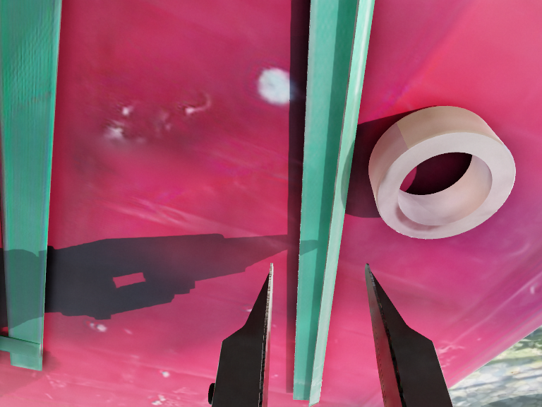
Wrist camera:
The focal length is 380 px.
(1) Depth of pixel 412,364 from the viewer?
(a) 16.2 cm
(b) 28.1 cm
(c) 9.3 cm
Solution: (c) 9.3 cm
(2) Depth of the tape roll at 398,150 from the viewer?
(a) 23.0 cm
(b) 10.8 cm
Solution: (b) 10.8 cm
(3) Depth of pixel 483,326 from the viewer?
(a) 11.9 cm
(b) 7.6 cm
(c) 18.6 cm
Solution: (c) 18.6 cm
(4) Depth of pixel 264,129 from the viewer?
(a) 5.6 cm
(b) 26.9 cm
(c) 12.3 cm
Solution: (c) 12.3 cm
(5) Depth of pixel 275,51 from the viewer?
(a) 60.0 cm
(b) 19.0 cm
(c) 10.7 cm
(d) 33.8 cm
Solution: (c) 10.7 cm
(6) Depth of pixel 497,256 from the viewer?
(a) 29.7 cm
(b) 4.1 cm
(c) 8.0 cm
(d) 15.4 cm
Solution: (d) 15.4 cm
